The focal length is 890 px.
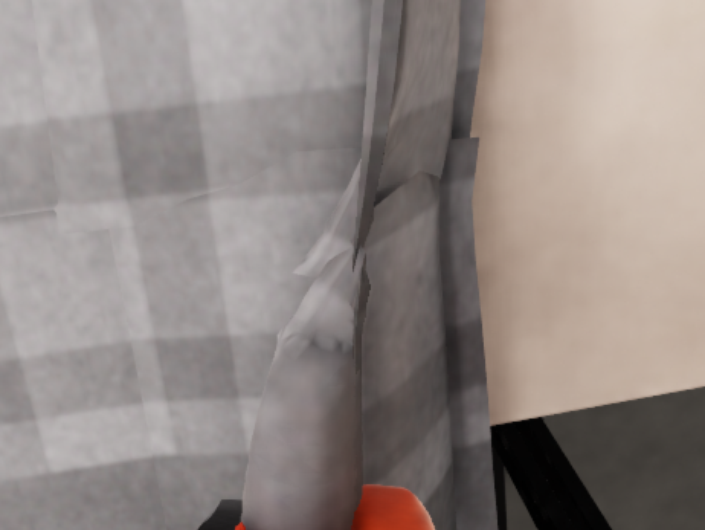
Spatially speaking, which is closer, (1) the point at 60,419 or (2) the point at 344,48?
(2) the point at 344,48

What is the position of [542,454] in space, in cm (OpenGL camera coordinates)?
(12.3, -12.3, -60.4)

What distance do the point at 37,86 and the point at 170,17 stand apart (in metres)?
0.023

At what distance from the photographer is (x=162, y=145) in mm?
137

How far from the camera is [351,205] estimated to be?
11.4 centimetres

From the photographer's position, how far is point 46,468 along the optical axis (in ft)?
0.535

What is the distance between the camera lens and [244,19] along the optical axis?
0.427 feet

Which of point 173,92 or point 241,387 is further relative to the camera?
point 241,387

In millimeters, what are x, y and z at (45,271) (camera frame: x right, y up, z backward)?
(-52, -1, -145)

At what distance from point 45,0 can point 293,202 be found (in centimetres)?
4.9

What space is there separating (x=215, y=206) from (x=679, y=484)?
1.249 meters

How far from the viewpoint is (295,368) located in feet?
0.355

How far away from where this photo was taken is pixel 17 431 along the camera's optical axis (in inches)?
6.23

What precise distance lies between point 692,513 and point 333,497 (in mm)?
1315

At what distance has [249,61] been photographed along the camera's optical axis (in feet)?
0.436

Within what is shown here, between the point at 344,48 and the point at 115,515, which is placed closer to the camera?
the point at 344,48

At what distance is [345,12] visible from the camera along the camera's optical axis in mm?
132

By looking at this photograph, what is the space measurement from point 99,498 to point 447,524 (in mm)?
65

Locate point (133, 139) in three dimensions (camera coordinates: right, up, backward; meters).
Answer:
(-0.034, 0.020, -0.136)

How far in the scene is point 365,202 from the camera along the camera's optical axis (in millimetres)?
110
